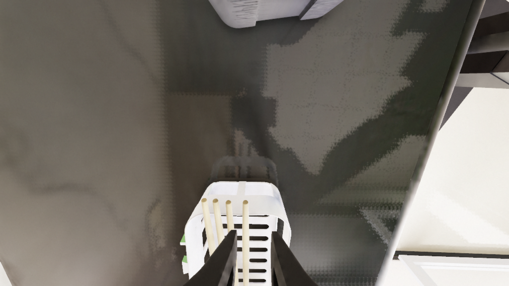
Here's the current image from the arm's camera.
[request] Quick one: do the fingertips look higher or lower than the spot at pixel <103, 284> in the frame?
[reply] In the frame, the fingertips appear higher than the spot at pixel <103, 284>.
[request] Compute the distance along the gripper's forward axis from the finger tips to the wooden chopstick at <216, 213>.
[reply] The approach-axis offset between the TCP and the wooden chopstick at <216, 213> is 59 mm.
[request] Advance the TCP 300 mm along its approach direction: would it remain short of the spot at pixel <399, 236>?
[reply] nope
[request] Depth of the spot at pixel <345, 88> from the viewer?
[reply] The range from the camera to the spot at pixel <345, 88> is 202 mm.
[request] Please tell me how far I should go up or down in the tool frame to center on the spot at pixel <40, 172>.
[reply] For the arm to point straight at the spot at pixel <40, 172>, its up/down shift in the gripper's frame is 30 mm down.
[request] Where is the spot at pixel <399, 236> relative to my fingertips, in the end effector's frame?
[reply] In the end effector's own frame, reaching the spot at pixel <399, 236> takes a move of 196 mm right, 128 mm down and 140 mm forward.
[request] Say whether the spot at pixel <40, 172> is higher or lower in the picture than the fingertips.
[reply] In the picture, the spot at pixel <40, 172> appears higher than the fingertips.
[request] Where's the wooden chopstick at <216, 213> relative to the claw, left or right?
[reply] To bring the tool in line with the wooden chopstick at <216, 213>, nudge it left.
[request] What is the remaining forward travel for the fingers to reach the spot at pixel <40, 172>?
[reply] Along the tool axis, the spot at pixel <40, 172> sits beyond the tool tip by 128 mm.
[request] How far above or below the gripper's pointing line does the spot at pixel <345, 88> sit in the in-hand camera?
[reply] The gripper-frame vertical offset from the gripper line to the spot at pixel <345, 88> comes out to 66 mm up.
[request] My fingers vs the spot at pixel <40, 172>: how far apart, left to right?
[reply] The TCP must translate sideways to align with the spot at pixel <40, 172>, by 256 mm left.
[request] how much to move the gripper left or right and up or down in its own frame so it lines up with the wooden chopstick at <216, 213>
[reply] Aligning the claw with the wooden chopstick at <216, 213> in the tool frame takes 32 mm left and 30 mm down.
